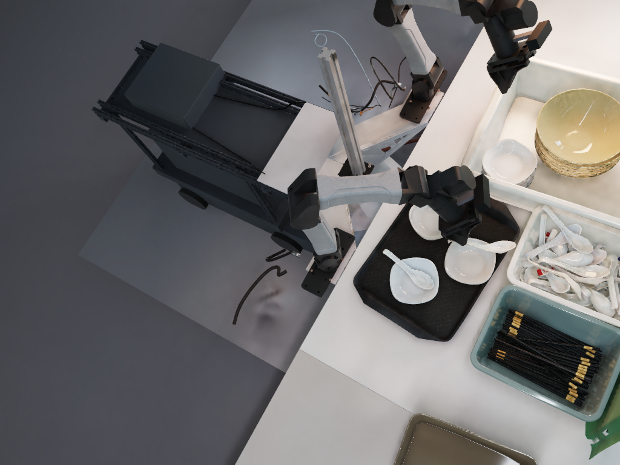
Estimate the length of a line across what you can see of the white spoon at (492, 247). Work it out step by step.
True size ≈ 9.3 cm
Opposite edges: (474, 247), (514, 247)
Size in pixels = 514 − 474 = 40 px
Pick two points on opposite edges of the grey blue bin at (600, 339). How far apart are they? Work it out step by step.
True size ≈ 23.1 cm
Opposite edges: (530, 395), (571, 308)
Size in pixels = √((571 − 530)² + (395 − 308)²) = 96 px
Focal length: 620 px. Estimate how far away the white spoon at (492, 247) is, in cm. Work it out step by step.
Depth = focal length × true size ÷ size in pixels = 620 × 9.3 ÷ 40 = 144.2 cm
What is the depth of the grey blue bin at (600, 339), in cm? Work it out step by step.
Depth = focal length × true size ÷ size in pixels = 620 × 23.1 ÷ 96 = 149.2 cm
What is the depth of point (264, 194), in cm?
226.0
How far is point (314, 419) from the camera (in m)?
1.59
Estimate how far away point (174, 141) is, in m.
2.29
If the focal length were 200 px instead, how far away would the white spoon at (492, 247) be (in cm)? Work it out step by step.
Depth = focal length × true size ÷ size in pixels = 200 × 9.3 ÷ 40 = 46.5 cm
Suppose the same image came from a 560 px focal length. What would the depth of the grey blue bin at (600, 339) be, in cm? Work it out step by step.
Depth = focal length × true size ÷ size in pixels = 560 × 23.1 ÷ 96 = 134.8 cm
